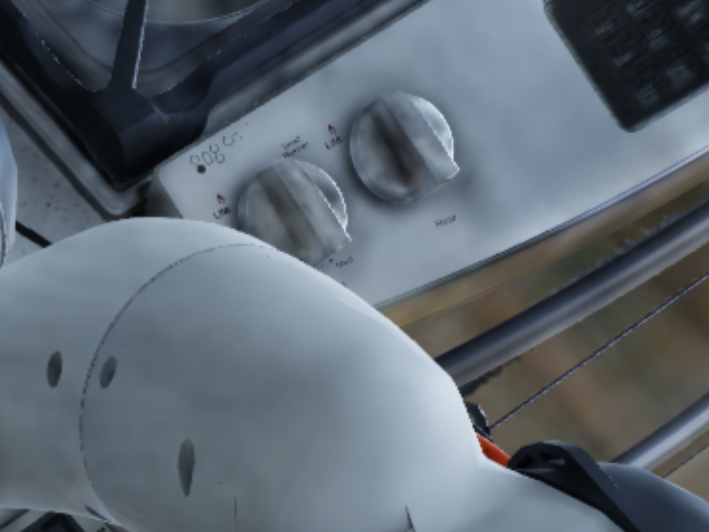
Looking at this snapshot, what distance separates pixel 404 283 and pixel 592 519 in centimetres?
64.0

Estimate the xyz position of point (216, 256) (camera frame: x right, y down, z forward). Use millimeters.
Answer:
(-47, -3, 1299)

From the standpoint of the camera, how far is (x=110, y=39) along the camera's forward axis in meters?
1.964

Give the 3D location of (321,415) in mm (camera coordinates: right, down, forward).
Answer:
(-10, 48, 1226)

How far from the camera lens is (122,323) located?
4.224 feet

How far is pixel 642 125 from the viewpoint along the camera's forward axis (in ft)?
6.411

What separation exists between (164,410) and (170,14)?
0.737m

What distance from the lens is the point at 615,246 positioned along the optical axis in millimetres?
2196

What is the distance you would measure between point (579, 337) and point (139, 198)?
0.481m

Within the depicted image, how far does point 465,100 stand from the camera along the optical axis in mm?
1920

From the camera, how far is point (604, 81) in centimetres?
195.1

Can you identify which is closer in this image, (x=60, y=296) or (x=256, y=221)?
(x=60, y=296)

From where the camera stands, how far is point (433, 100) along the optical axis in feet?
6.278

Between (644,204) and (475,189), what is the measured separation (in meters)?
0.104

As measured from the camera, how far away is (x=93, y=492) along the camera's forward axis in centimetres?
131.1

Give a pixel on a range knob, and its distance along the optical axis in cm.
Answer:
(406, 150), 187.4 cm

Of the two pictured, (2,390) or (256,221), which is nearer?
(2,390)

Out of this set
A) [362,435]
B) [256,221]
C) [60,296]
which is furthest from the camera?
[256,221]
